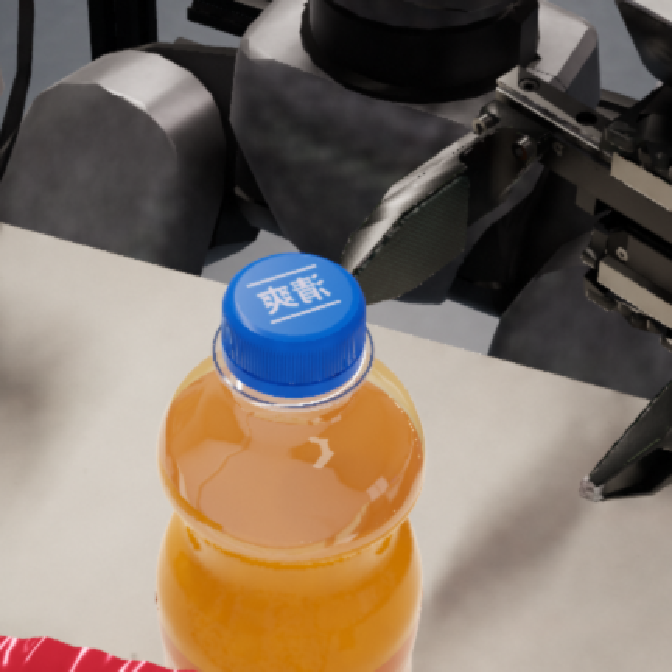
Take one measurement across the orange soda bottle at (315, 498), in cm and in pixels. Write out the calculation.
Real size ≈ 5.2 cm
Opposite edges: (166, 498), (418, 498)
Size in the image = 418 - 166 = 252 px
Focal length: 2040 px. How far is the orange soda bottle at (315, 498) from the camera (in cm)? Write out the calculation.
Distance = focal length * real size / size in the image = 2040 * 5.2 / 252 = 42.1 cm
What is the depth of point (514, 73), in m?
0.55
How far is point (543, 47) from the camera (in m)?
0.81
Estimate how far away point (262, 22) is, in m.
0.82
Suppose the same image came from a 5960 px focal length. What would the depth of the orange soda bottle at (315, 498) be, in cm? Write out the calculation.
Distance = focal length * real size / size in the image = 5960 * 5.2 / 252 = 123.0 cm
